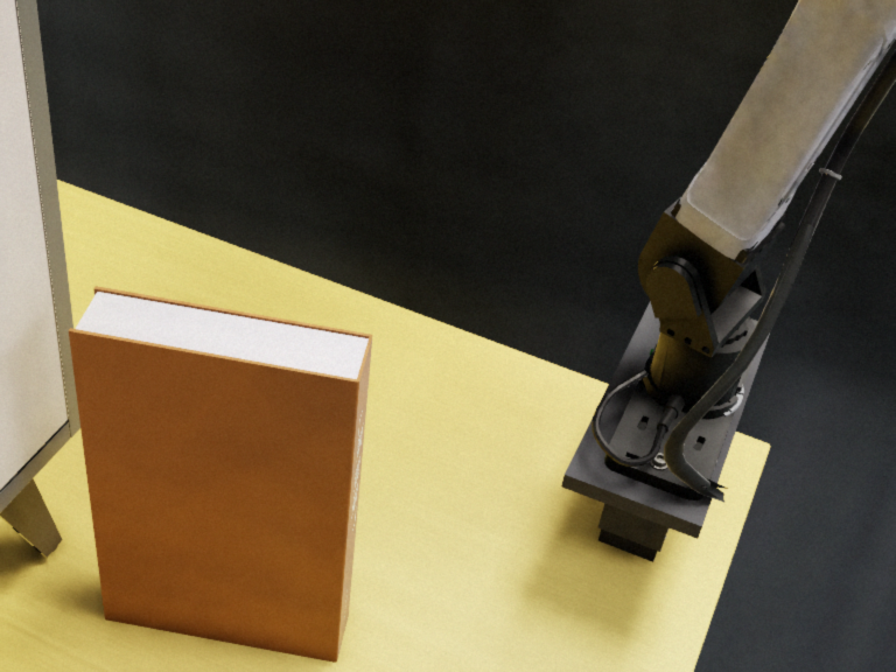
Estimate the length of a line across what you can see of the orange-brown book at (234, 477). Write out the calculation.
Actual span ≈ 16.9 cm
Edge pixels: (84, 451), (357, 499)
Span in the image = √((357 - 84)² + (499 - 451)²) = 277 px
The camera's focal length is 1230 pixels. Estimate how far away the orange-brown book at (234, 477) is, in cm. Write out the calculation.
Distance = focal length · actual span / span in the image = 1230 · 16.9 / 277 = 75.0 cm
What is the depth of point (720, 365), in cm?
82.3
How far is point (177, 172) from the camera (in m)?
1.747
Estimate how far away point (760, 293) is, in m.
0.844
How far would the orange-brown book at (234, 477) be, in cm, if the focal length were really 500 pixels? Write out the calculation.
Distance = focal length · actual span / span in the image = 500 · 16.9 / 277 = 30.5 cm
